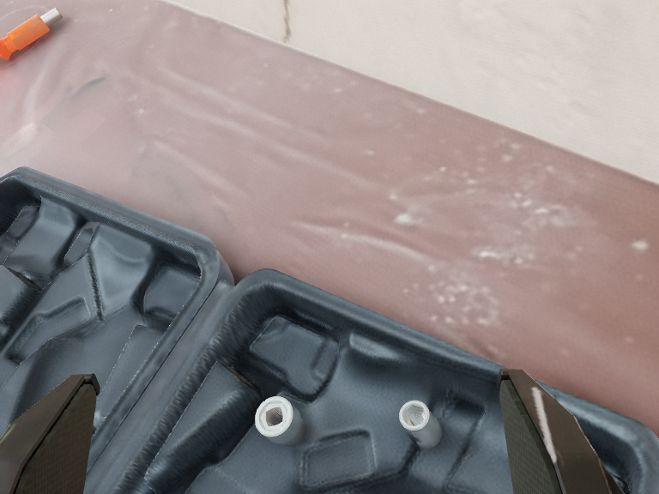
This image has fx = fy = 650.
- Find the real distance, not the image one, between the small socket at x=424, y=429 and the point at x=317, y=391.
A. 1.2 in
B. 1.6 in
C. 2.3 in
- C
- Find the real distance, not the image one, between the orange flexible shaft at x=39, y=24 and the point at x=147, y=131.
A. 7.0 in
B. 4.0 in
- A
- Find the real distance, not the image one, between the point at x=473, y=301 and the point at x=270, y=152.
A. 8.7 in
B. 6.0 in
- B
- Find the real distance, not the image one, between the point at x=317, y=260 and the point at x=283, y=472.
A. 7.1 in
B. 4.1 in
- B
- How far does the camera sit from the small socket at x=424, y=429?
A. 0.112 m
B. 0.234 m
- B
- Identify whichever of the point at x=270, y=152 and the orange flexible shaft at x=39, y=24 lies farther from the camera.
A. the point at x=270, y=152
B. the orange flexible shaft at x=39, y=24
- B
